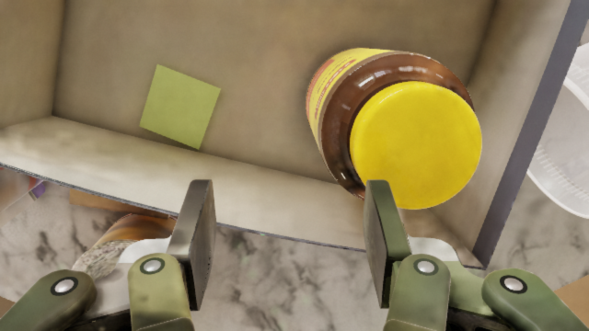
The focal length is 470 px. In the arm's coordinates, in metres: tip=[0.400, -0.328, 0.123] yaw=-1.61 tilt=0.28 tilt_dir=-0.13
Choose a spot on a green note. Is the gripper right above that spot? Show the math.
Green note: pixel (170, 105)
Spot straight below the gripper: (285, 111)
Error right in the picture ≈ -0.087 m
Error up in the picture ≈ 0.006 m
Picture right, in the arm's axes = (cos(yaw), sin(yaw)) = (cos(-1.61), sin(-1.61)) = (-0.039, -0.999)
Picture up, in the arm's axes = (-sin(yaw), cos(yaw)) = (0.999, -0.039)
Move = error right * picture right + error up * picture up = -0.087 * (-0.039, -0.999) + 0.006 * (0.999, -0.039) = (0.009, 0.087) m
New position = tip + move = (0.400, -0.328) + (0.009, 0.087) = (0.409, -0.241) m
Distance to move = sqrt(0.009^2 + 0.087^2) = 0.087 m
Lined up (within 0.02 m)? 0.087 >= 0.02, so no
